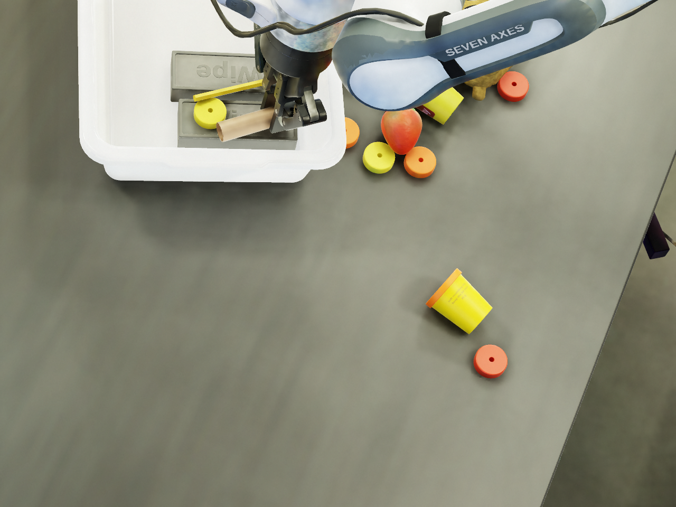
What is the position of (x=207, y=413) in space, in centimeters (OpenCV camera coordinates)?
(-13.0, 15.9, 194.1)

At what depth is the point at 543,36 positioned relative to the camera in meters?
1.665

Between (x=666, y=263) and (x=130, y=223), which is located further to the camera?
(x=666, y=263)

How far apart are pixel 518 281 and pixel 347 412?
0.243m

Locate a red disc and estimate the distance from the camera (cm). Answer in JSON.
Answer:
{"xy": [491, 362], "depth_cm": 199.8}

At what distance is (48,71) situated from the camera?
208.5 cm

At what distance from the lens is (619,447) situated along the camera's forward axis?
279.1cm

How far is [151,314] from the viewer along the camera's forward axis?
6.491 ft

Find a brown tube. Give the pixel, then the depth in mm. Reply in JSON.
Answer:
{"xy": [250, 127], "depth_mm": 2019}

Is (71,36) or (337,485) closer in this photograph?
(337,485)

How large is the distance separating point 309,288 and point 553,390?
27.2 centimetres

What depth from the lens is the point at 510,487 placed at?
76.89 inches

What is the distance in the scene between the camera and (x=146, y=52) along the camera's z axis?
2109mm

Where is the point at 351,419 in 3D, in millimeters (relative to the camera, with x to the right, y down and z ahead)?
(14, 166, 1960)

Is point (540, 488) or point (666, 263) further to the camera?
point (666, 263)

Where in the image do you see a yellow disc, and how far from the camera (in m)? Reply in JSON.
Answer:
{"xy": [379, 155], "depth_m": 2.091}

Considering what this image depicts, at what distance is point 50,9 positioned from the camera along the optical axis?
2119mm

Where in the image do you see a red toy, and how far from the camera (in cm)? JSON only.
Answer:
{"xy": [401, 130], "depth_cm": 207.0}

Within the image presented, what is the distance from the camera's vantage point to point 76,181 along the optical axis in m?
2.032

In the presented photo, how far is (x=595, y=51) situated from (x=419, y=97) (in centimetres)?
51.3

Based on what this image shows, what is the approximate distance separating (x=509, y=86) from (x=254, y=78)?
0.285m
